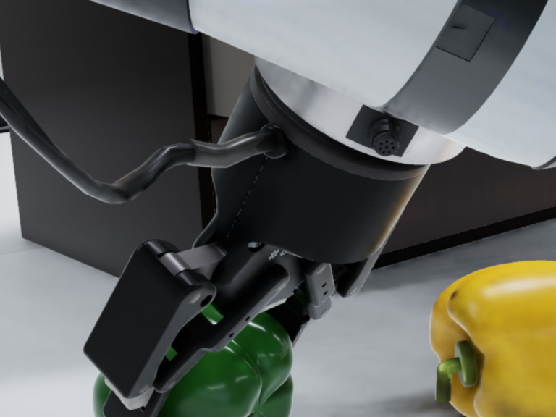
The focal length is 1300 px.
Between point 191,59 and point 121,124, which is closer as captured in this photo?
point 191,59

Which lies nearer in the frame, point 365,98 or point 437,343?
point 365,98

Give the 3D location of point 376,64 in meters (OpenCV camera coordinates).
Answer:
(0.024, -0.036, 0.322)

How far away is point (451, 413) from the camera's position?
601mm

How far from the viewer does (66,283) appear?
0.84m

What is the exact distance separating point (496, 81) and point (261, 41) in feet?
0.20

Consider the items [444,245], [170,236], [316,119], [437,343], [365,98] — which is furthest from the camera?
[444,245]

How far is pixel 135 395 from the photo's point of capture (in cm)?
49.2

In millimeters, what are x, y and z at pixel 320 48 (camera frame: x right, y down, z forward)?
(10, -40, 323)

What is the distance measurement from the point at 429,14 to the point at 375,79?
0.086ft

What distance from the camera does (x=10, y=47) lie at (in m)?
0.92

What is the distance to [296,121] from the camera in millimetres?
454

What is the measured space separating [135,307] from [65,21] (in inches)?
15.87

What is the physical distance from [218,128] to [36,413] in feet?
0.65

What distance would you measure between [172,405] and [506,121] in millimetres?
261

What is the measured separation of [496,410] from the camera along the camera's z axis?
21.85 inches

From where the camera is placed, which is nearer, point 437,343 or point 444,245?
point 437,343

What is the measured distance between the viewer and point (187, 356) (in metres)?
0.50

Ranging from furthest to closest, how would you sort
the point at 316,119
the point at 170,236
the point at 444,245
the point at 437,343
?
the point at 444,245
the point at 170,236
the point at 437,343
the point at 316,119

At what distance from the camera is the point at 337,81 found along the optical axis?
33.7 cm

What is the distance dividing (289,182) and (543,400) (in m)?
0.16

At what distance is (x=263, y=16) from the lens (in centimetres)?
31.8

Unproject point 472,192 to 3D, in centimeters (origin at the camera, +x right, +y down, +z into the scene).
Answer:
(12.9, -1.0, 86.7)
